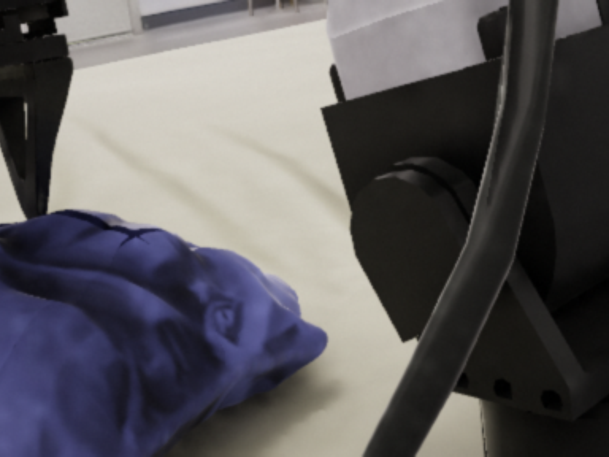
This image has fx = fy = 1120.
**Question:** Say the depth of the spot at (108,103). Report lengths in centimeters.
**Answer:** 142.7 centimeters

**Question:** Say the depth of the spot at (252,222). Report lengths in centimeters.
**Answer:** 78.1 centimeters

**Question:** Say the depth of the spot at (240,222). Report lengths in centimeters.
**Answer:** 78.5 centimeters

